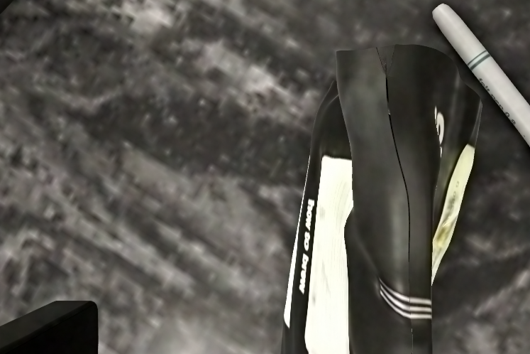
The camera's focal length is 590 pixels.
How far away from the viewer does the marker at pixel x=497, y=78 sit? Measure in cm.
Approximately 26.3 centimeters.

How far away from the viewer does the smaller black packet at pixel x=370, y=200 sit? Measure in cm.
Approximately 14.4 centimeters.

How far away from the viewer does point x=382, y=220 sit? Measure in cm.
Approximately 14.3 centimeters.

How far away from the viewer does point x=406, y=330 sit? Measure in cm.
Approximately 14.2 centimeters.

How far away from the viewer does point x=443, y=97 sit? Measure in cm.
Approximately 15.9 centimeters.

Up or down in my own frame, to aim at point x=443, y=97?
Direction: up.

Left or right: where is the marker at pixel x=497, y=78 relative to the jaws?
The answer is right.

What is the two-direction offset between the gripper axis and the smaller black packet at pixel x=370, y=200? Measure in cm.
Slide 0.4 centimeters to the right and 2.6 centimeters up.

